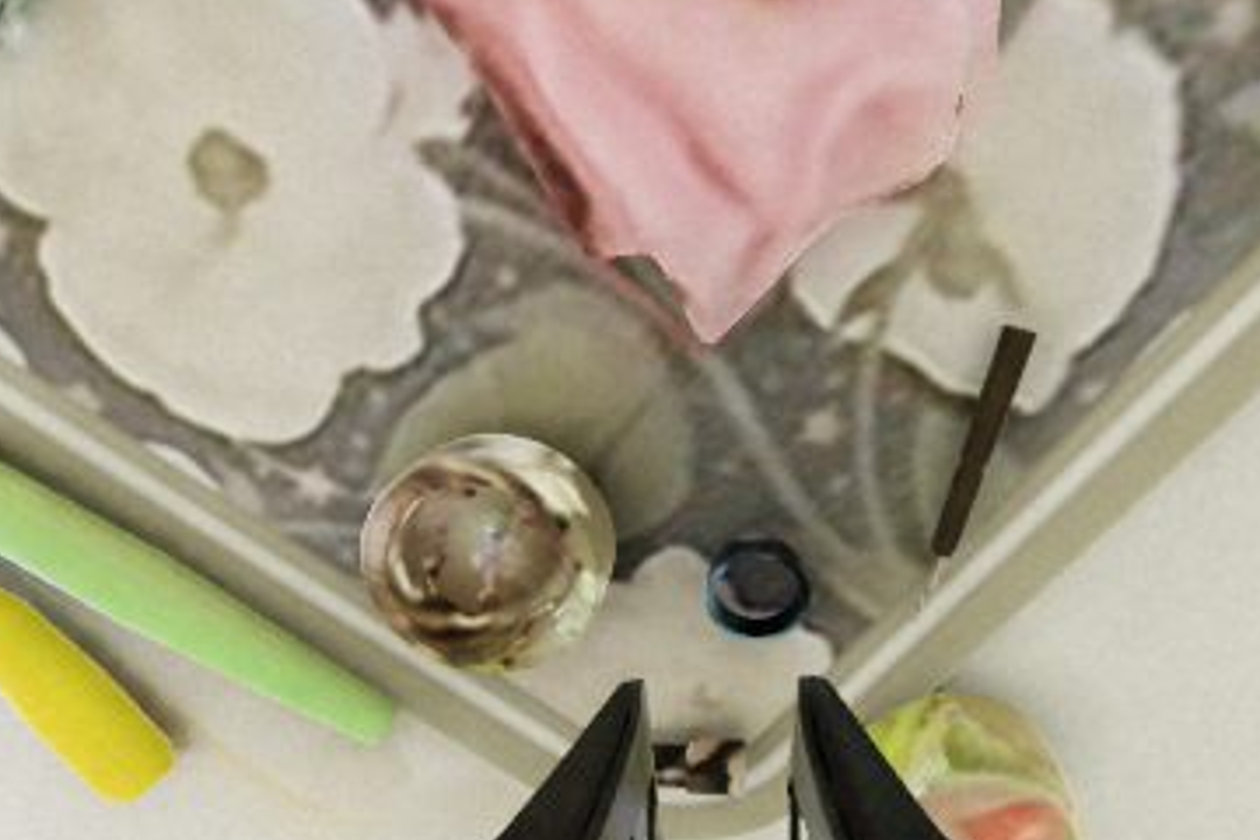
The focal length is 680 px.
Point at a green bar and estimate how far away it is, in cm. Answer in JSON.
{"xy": [22, 505], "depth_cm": 13.4}
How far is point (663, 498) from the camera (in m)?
0.142
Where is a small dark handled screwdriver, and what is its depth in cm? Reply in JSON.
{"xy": [1009, 351], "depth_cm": 12.6}
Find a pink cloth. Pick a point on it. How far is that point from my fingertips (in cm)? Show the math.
Where the fingertips would meet: pixel (717, 721), depth: about 9.4 cm
Pink cloth: pixel (582, 57), depth: about 11.0 cm
Ahead = object depth - fingertip depth = 11.0 - 9.4 = 1.6 cm
Right of the fingertips: about -2.2 cm
Down from the fingertips: about -10.0 cm
Straight-line distance = sqrt(ahead^2 + right^2 + down^2) = sqrt(1.6^2 + (-2.2)^2 + (-10.0)^2) = 10.4 cm
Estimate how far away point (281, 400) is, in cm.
13.6
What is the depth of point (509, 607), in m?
0.143
